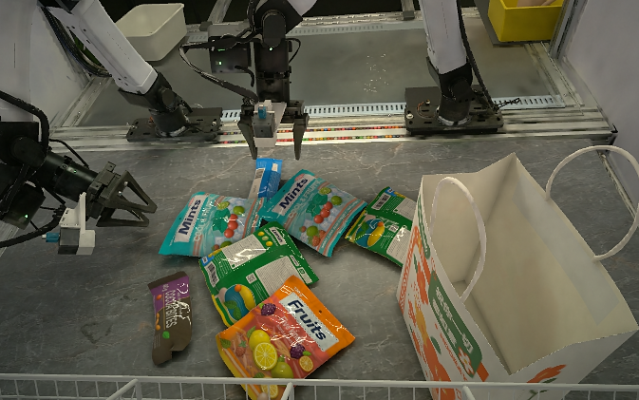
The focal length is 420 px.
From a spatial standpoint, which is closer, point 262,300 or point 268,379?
point 268,379

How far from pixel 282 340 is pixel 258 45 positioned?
0.45 meters

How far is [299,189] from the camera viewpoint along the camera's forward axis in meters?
0.77

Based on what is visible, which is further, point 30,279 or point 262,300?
point 30,279

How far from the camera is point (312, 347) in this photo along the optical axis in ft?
1.91

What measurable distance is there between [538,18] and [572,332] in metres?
0.88

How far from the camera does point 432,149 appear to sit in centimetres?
84.8

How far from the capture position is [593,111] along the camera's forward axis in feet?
2.92

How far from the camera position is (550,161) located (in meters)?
0.80

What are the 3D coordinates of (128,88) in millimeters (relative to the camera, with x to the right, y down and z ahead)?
(-358, -209, 804)

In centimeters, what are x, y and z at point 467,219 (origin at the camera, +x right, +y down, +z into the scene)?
(18.6, 2.5, 52.3)

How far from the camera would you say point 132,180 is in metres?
0.71

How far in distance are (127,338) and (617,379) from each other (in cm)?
68.4

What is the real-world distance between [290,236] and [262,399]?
27.2cm

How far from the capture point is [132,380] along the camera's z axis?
0.29m

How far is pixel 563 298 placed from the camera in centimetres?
42.0

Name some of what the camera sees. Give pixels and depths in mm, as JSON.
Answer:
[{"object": "orange snack bag", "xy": [303, 330], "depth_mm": 599}, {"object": "teal snack bag", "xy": [195, 230], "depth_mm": 723}, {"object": "white paper bag", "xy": [485, 311], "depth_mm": 604}, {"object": "purple snack pack", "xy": [178, 314], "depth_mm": 641}]

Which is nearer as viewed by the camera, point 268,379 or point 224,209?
point 268,379
